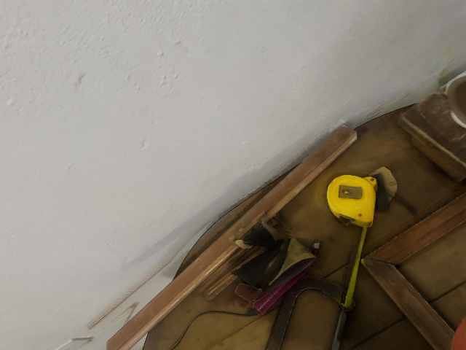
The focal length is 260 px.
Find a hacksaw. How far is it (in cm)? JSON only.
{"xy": [307, 284], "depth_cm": 50.2}
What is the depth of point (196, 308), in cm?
56.9
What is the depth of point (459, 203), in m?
0.455
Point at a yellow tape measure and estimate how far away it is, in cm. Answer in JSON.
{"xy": [353, 205], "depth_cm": 50.4}
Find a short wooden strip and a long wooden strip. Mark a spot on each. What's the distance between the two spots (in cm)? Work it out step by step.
Short wooden strip: at (218, 286), depth ≈ 54.6 cm
Long wooden strip: at (203, 271), depth ≈ 52.4 cm
Difference across the image ≈ 4.8 cm
Depth difference = 54.6 - 52.4 = 2.2 cm
Total distance = √(difference across the image² + depth difference²) = √(4.8² + 2.2²) = 5.3 cm
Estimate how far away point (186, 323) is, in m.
0.562
